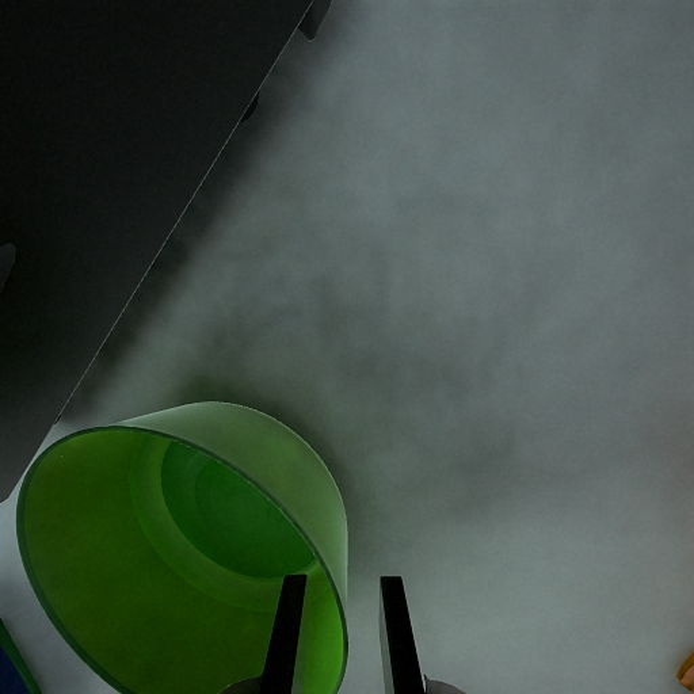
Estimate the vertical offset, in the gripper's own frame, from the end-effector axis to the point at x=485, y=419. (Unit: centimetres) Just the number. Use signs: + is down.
-5.0
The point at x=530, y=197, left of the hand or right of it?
right
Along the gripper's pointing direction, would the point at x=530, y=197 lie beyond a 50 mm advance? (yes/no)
No
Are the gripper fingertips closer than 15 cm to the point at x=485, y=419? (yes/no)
Yes
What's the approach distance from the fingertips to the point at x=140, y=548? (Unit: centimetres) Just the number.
4.2
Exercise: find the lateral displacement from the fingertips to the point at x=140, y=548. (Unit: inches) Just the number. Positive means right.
-3.7
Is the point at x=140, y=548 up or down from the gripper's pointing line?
down
